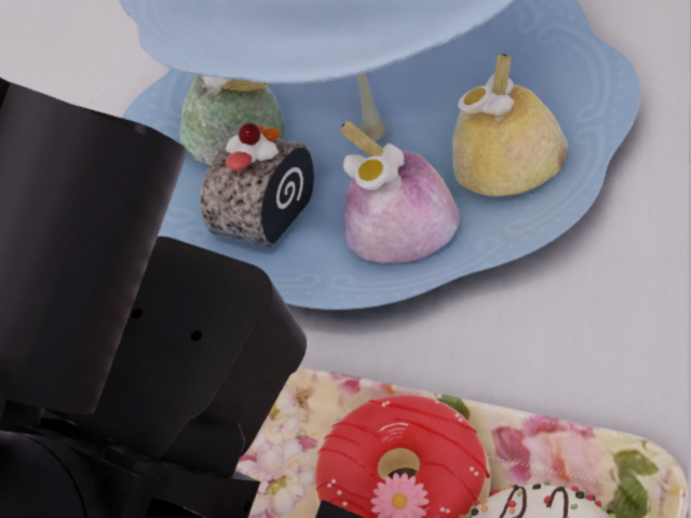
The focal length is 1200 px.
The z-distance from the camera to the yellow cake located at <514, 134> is 55.4 centimeters.
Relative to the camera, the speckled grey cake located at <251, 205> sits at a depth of 55.1 centimeters.
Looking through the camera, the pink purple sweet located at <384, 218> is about 54.0 centimeters away.
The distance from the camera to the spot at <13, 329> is 23.1 centimeters.
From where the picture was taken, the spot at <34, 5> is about 77.0 centimeters away.
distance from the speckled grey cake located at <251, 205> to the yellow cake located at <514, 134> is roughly 12.6 centimeters
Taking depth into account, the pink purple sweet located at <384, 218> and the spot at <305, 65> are 7.9 centimeters apart.
